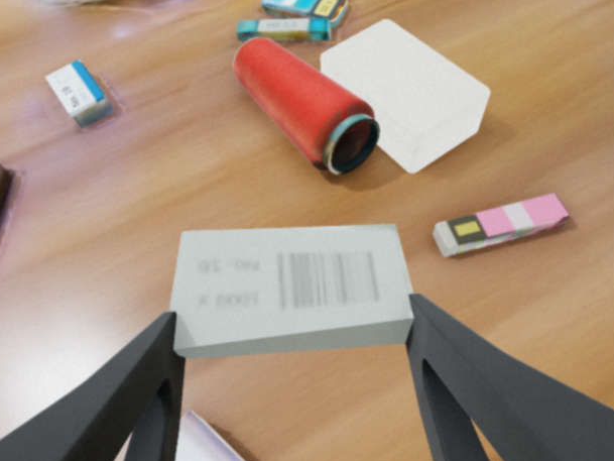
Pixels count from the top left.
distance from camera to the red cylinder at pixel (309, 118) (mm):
289
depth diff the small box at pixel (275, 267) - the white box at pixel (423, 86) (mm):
-187
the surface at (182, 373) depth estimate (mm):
114
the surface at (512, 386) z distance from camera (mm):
70
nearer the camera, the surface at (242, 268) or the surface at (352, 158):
surface at (242, 268)
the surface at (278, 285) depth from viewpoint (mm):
115
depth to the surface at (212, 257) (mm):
120
